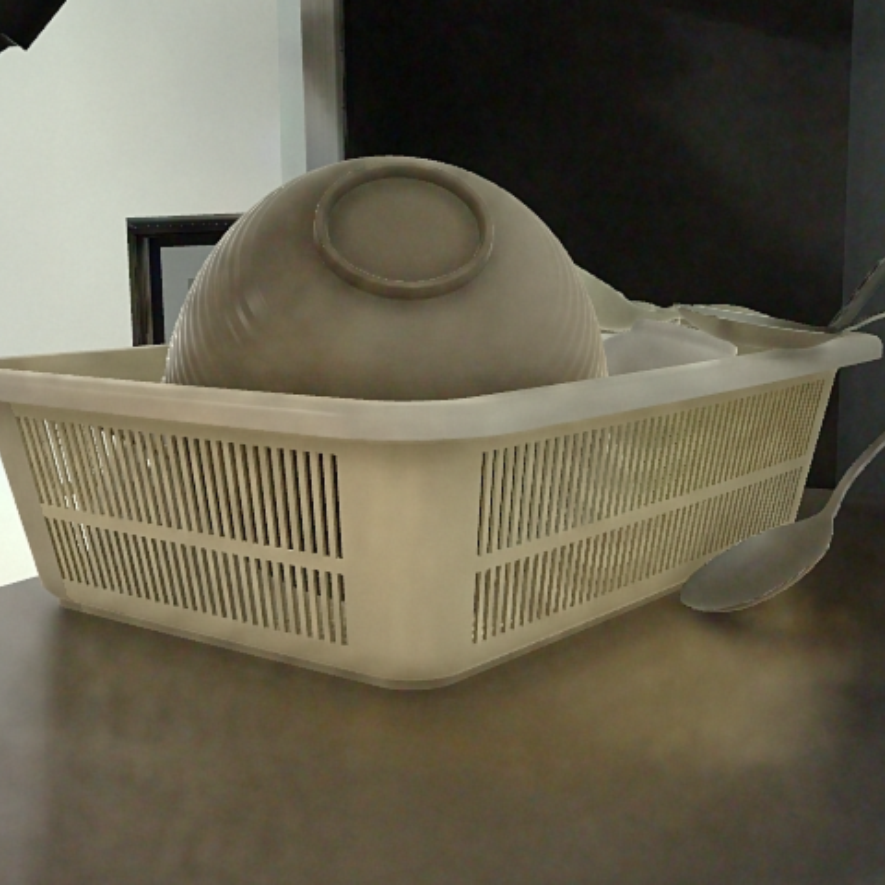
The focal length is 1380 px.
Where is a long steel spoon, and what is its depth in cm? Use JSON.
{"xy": [758, 555], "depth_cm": 58.5}
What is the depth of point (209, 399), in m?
0.451
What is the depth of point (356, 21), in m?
0.968
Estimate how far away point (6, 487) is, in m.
2.186
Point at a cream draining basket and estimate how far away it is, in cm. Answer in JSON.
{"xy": [391, 531], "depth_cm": 44.2}
